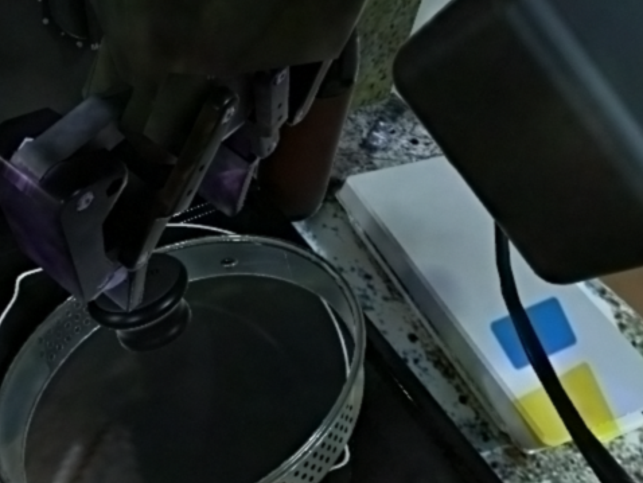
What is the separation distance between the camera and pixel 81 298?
0.557 feet

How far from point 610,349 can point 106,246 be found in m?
0.46

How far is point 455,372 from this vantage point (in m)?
0.56

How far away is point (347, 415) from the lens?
286mm

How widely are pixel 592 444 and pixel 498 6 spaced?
0.483 feet

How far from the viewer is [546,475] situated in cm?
51.5

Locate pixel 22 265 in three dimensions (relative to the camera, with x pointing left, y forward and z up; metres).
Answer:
(0.242, 0.463, -0.020)

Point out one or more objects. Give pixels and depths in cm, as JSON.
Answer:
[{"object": "glass lid", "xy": [163, 440], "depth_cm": 25.7}]

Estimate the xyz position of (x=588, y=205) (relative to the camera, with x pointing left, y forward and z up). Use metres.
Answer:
(-0.030, 0.074, 0.004)

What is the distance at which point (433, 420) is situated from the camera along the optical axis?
45.9 cm

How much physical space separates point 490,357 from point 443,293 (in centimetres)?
6.3

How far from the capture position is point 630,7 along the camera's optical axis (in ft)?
0.25

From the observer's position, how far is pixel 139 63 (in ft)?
0.44

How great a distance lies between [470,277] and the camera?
1.785ft
